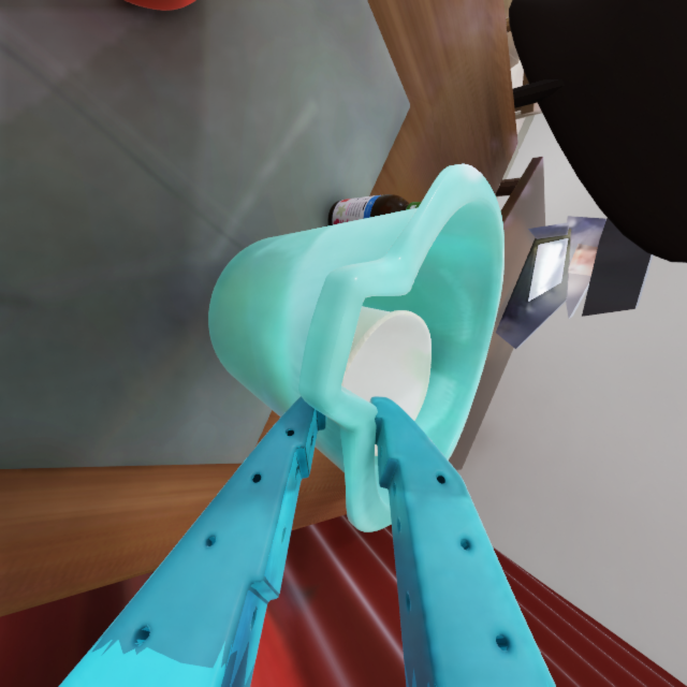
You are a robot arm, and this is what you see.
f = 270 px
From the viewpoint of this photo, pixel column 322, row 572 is 67 centimetres away.
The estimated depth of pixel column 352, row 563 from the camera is 77 centimetres.
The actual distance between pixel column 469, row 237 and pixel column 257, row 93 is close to 18 centimetres.
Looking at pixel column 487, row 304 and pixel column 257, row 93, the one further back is pixel column 257, row 93.
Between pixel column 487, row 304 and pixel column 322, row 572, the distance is 81 centimetres.
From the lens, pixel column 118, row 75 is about 13 centimetres away.
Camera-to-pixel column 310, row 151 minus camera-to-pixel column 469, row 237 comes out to 10 centimetres.
